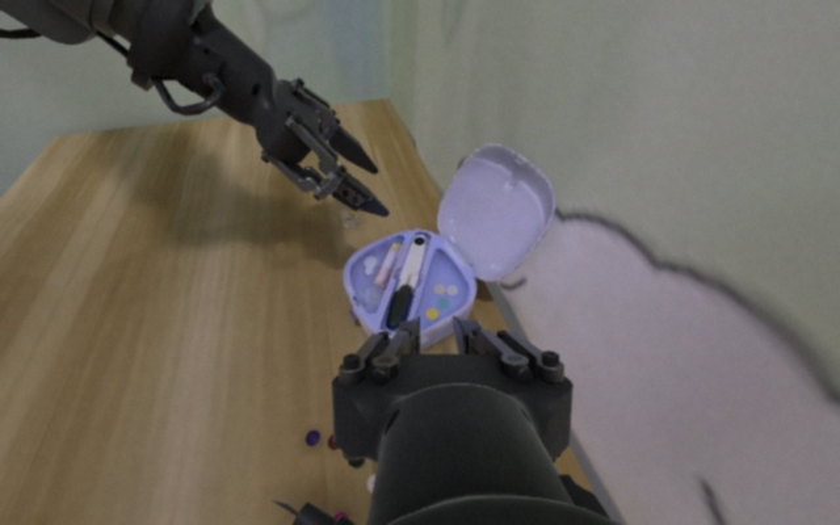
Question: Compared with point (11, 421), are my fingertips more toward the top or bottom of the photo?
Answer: Top.

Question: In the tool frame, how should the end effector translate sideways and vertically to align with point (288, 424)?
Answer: Left: 12.3 cm, down: 9.2 cm.

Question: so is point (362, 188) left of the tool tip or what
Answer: Yep.

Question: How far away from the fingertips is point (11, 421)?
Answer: Approx. 36.9 cm.

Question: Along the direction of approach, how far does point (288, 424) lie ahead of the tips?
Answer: Approx. 0.7 cm.

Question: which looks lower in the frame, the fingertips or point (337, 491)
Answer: Point (337, 491).

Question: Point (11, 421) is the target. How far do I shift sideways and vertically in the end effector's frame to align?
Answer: Left: 35.8 cm, down: 9.1 cm.

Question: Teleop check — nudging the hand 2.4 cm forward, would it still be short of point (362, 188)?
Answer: Yep.

